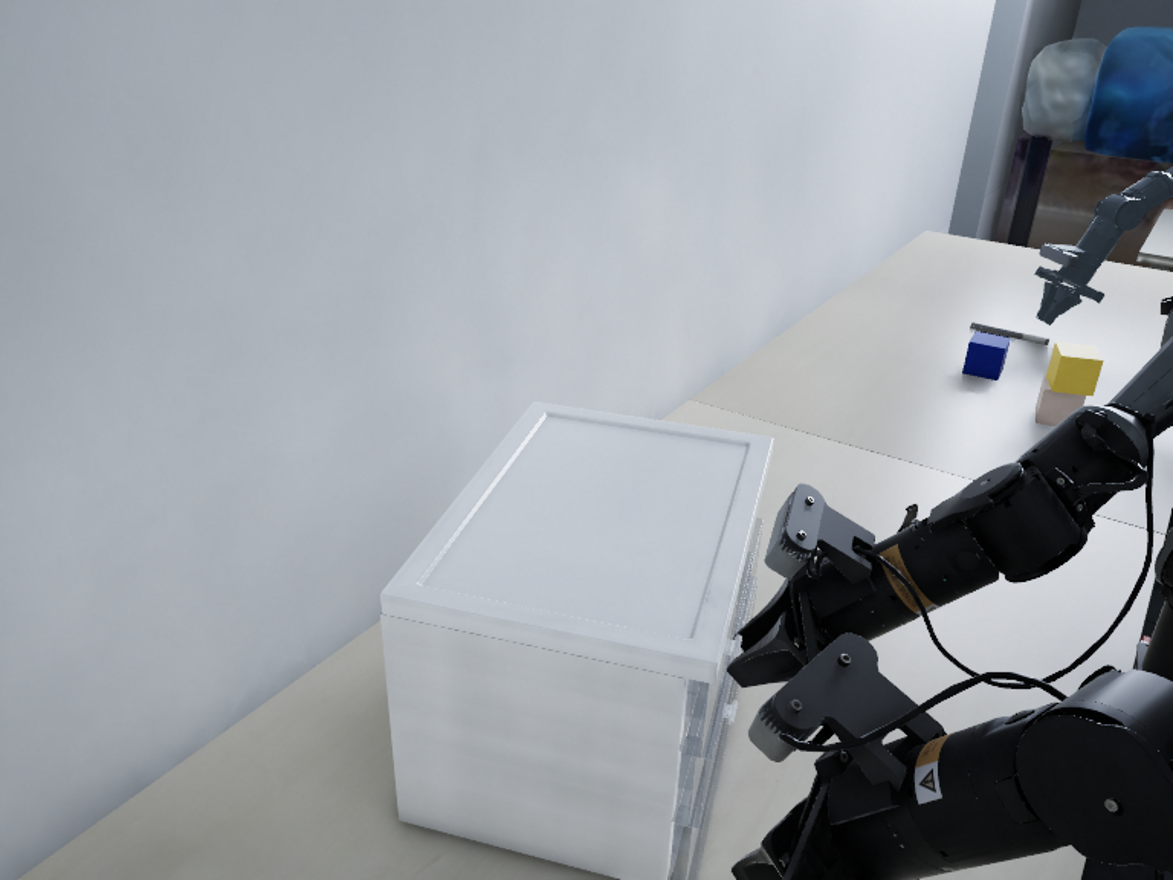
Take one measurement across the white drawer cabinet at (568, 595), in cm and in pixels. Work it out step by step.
Actual size ≈ 41.2 cm
Opposite edges: (529, 855), (596, 411)
Apparent size = √((596 - 529)² + (855 - 411)²) = 449 px
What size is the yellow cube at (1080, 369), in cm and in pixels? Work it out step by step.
Actual size ≈ 7.8 cm
Opposite edges: (1048, 365), (1101, 372)
Apparent size = √((1101 - 1048)² + (372 - 365)²) = 53 px
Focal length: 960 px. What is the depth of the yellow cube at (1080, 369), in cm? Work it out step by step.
Distance from the camera = focal length × actual size / apparent size = 960 × 7.8 / 53 = 141.3 cm
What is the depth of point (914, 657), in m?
1.013
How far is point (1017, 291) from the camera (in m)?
2.106
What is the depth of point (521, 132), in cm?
101.4
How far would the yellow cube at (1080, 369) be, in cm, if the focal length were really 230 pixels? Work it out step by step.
Distance from the camera = focal length × actual size / apparent size = 230 × 7.8 / 53 = 33.8 cm
